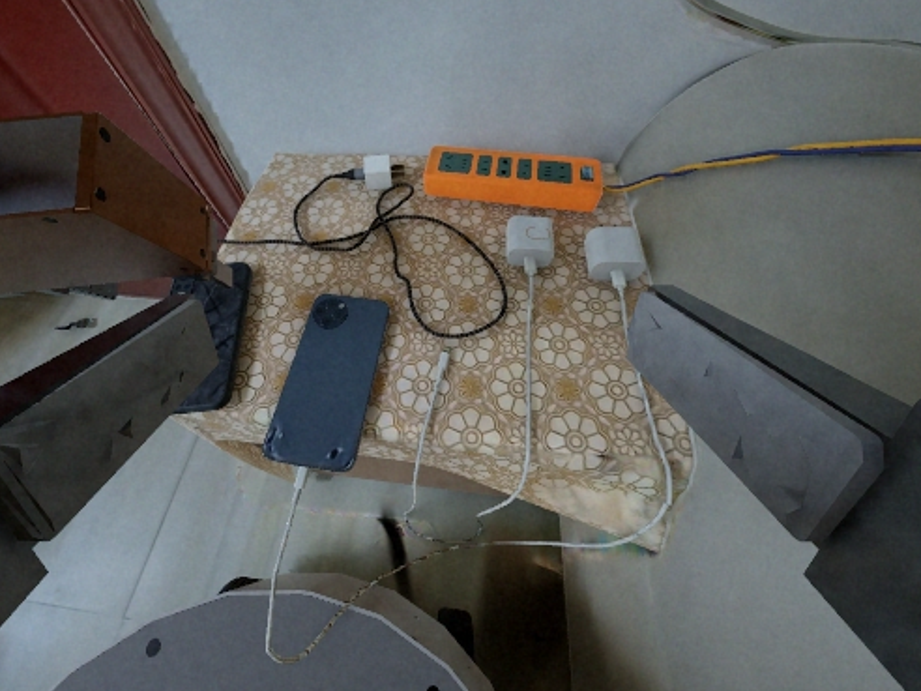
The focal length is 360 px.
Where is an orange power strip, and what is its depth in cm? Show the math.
Pixel: (541, 173)
Edges: (425, 170), (602, 186)
Span in pixels = sqrt((602 - 425)^2 + (186 - 170)^2) = 178 px
True span ≈ 18.5 cm
Depth = focal length * true span / span in pixels = 360 * 18.5 / 178 = 37.4 cm
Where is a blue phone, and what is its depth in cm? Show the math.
Pixel: (313, 416)
Edges: (306, 466), (345, 296)
Span in pixels = sqrt((345 - 306)^2 + (466 - 296)^2) = 174 px
True span ≈ 14.5 cm
Depth = focal length * true span / span in pixels = 360 * 14.5 / 174 = 30.0 cm
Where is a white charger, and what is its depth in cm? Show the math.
Pixel: (613, 251)
Edges: (610, 226), (620, 290)
Span in pixels = sqrt((620 - 610)^2 + (290 - 226)^2) = 65 px
True span ≈ 6.1 cm
Depth = focal length * true span / span in pixels = 360 * 6.1 / 65 = 33.8 cm
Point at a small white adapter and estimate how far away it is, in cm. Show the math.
Pixel: (375, 178)
Edges: (341, 173), (404, 173)
Span in pixels = 404 - 341 = 63 px
True span ≈ 7.2 cm
Depth = focal length * true span / span in pixels = 360 * 7.2 / 63 = 41.1 cm
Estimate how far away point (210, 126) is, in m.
0.470
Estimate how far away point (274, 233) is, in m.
0.393
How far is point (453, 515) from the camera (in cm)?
66.1
